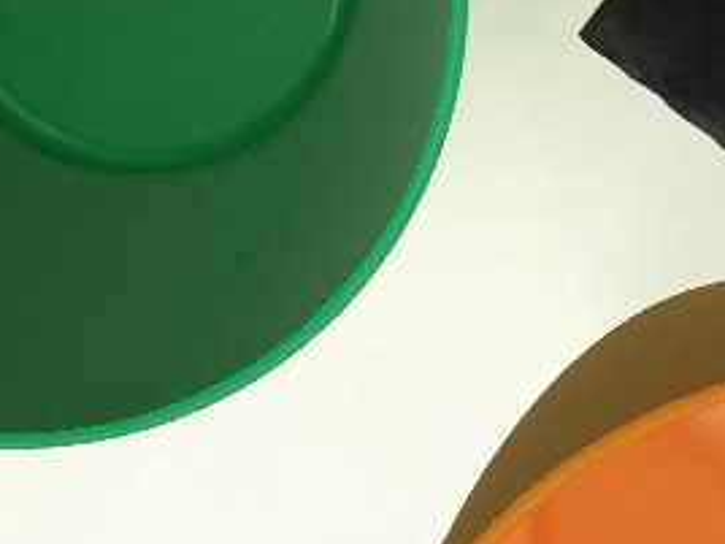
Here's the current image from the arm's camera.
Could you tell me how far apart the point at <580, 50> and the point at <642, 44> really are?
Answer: Approximately 0.8 centimetres.
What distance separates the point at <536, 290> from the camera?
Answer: Approximately 25.6 centimetres.
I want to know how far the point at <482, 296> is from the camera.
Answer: Approximately 25.7 centimetres.
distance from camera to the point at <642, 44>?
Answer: Approximately 25.0 centimetres.
